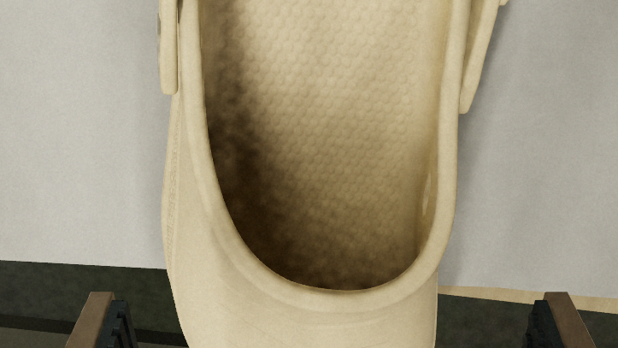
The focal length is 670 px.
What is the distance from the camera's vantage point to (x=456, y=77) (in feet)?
0.60

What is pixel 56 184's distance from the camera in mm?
274

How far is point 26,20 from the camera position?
240 millimetres

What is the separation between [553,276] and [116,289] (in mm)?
936

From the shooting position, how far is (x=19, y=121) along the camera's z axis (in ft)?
0.85

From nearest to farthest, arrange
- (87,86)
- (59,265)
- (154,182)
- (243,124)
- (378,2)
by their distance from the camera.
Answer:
1. (378,2)
2. (243,124)
3. (87,86)
4. (154,182)
5. (59,265)

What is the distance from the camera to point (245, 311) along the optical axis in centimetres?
21.7

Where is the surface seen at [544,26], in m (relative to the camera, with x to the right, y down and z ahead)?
(0.084, -0.053, 0.240)

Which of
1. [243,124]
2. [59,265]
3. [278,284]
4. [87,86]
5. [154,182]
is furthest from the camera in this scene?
[59,265]

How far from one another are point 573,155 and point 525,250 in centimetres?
4.9

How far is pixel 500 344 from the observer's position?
1180 mm

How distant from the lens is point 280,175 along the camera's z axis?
0.803 ft

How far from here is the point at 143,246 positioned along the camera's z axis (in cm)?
29.0

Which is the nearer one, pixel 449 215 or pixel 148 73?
pixel 449 215

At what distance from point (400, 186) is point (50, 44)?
5.41 inches

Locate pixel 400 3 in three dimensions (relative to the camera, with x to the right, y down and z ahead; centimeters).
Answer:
(2.8, -5.1, 20.2)

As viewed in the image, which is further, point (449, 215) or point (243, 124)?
point (243, 124)

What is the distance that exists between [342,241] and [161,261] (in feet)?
0.28

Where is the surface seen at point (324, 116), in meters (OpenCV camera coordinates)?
(0.005, -0.019, 0.228)

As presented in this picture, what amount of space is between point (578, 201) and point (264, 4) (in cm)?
15.9

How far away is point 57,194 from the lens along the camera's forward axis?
0.908 ft

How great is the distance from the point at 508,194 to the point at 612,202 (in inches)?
1.74

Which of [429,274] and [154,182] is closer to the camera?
[429,274]
